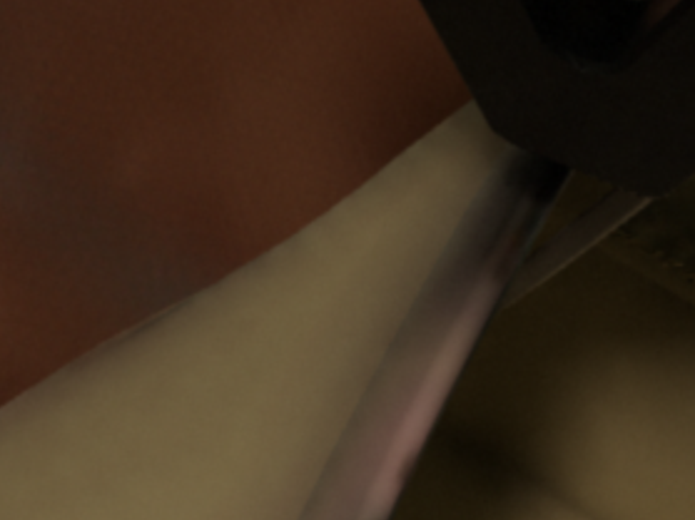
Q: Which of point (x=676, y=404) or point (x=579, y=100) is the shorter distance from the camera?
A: Point (x=579, y=100).
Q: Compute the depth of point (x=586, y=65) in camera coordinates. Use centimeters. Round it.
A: 16 centimetres.
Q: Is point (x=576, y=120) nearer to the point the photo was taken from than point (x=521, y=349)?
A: Yes.
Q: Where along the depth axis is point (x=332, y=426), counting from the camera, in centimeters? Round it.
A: 19 centimetres.
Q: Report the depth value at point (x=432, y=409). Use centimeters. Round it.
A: 18 centimetres.
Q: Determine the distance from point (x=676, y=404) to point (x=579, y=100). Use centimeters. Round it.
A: 15 centimetres.
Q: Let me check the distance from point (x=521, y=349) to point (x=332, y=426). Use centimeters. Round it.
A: 12 centimetres.
